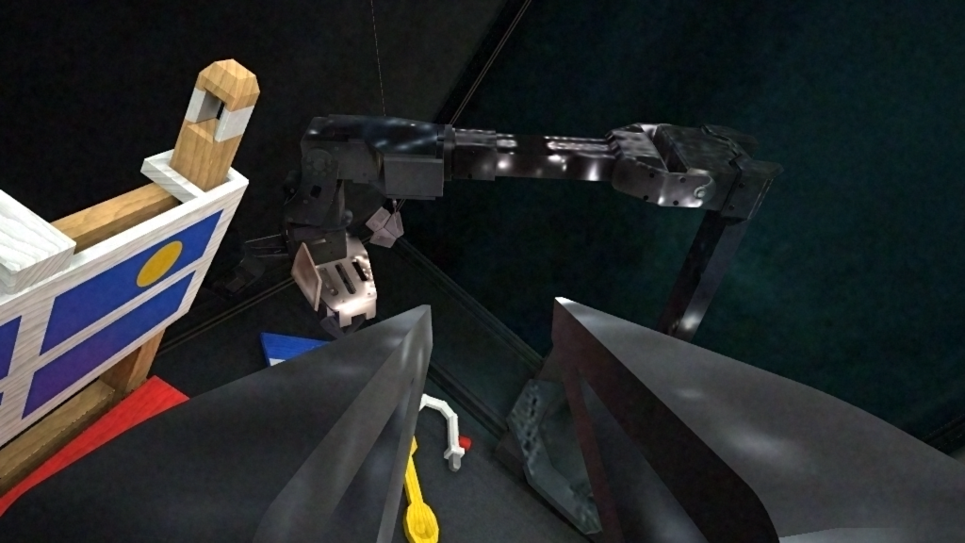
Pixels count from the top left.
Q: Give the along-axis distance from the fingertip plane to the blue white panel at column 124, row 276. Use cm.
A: About 10.2cm
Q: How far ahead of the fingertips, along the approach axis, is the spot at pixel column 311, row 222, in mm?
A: About 326mm
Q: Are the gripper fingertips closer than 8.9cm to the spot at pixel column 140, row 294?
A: Nope
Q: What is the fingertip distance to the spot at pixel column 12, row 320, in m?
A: About 0.169m
